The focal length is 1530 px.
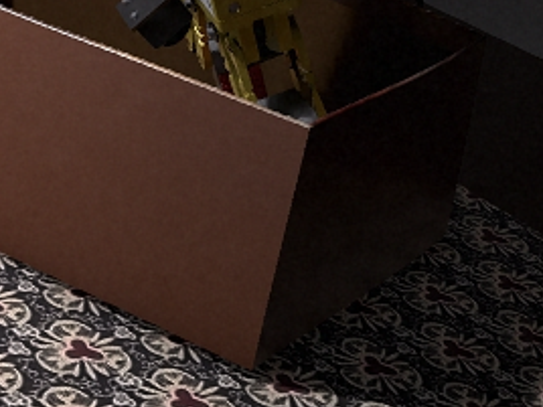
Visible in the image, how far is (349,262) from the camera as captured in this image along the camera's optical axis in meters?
0.686

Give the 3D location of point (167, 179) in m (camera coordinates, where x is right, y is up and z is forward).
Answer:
(-0.043, 0.010, 0.628)

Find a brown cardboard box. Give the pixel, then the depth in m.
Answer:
(102, 177), 0.643 m

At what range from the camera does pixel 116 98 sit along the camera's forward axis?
0.628 meters

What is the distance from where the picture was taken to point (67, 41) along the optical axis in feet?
2.073

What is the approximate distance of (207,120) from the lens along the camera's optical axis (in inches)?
24.11

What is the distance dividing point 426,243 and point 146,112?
208mm

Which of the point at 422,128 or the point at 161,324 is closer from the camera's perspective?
the point at 161,324

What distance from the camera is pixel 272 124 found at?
60.1cm

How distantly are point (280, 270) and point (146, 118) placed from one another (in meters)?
0.083

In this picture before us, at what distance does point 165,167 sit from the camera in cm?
62.7

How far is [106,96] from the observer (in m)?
0.630

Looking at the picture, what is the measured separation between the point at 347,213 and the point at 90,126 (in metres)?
0.117

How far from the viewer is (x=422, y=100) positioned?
2.268ft

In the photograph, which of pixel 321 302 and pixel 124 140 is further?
pixel 321 302

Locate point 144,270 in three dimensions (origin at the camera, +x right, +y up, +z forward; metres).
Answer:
(-0.054, -0.028, 0.647)

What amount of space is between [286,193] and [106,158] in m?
0.083

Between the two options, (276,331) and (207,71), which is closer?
(276,331)
